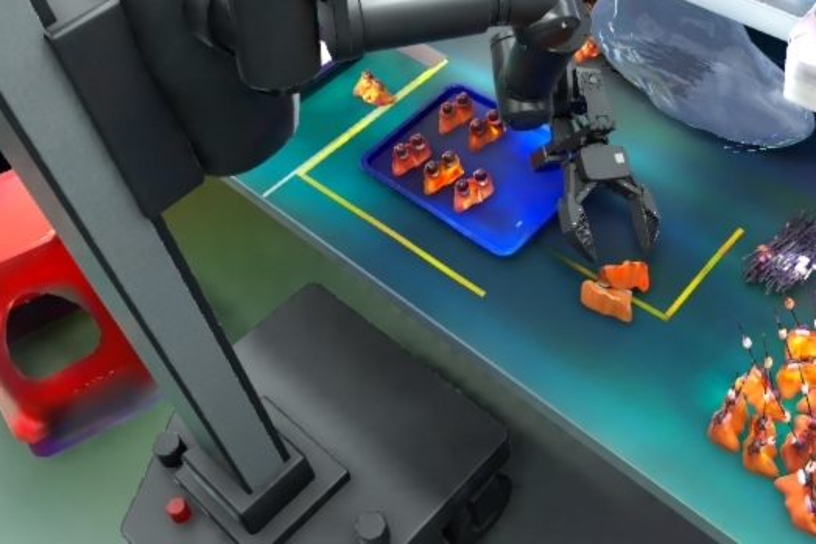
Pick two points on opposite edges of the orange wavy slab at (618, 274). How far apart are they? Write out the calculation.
Actual span: about 7.3 cm
Endpoints: (596, 273), (647, 276)
Span in the image = sqrt((647 - 596)^2 + (276 - 273)^2) = 51 px
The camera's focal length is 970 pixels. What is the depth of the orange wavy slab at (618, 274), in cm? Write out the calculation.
Distance = focal length * actual span / span in the image = 970 * 7.3 / 51 = 138.8 cm
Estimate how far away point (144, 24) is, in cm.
100.4
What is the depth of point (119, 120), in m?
1.06
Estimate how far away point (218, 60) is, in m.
1.05
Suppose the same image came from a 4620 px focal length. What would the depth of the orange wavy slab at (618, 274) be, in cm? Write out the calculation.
Distance = focal length * actual span / span in the image = 4620 * 7.3 / 51 = 661.3 cm
